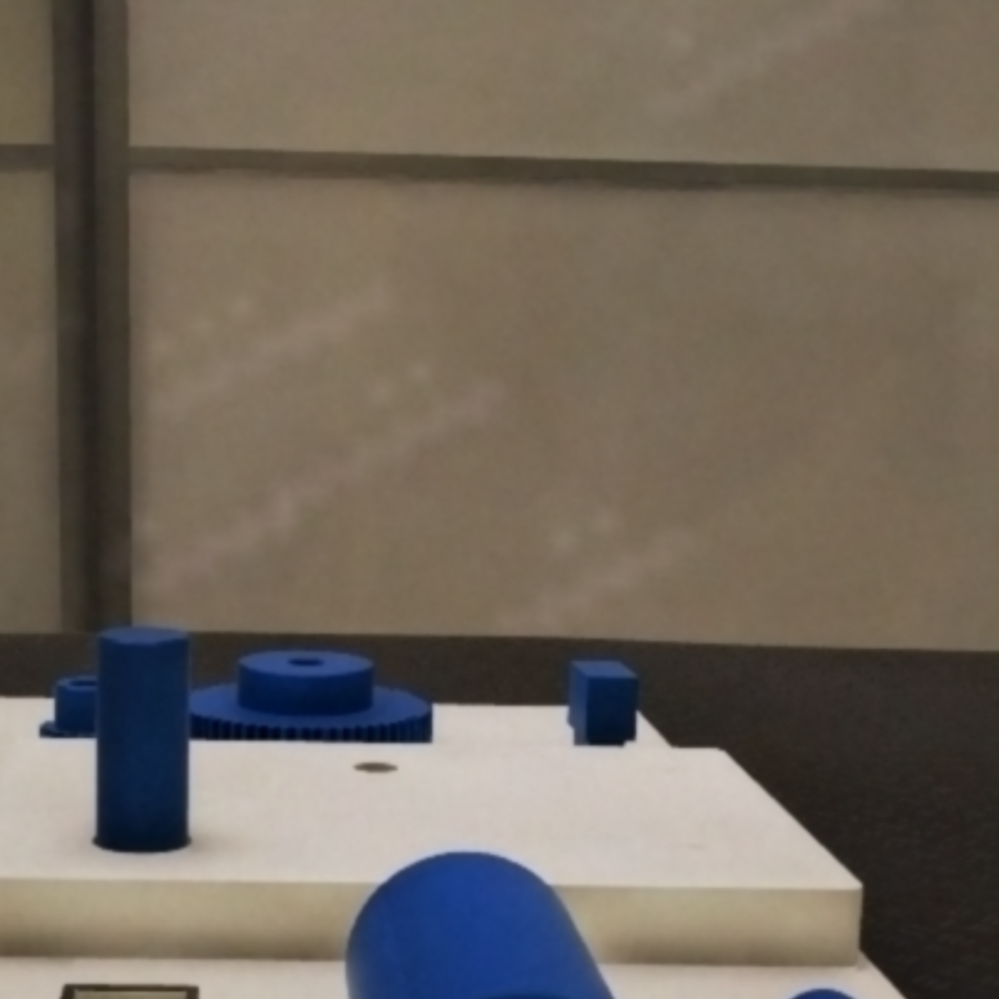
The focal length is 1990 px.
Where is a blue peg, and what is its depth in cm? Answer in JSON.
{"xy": [127, 796], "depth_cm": 33.7}
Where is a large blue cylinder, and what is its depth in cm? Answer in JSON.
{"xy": [458, 992], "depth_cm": 22.0}
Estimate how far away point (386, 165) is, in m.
1.33
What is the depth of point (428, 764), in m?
0.41
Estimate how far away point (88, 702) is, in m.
0.44
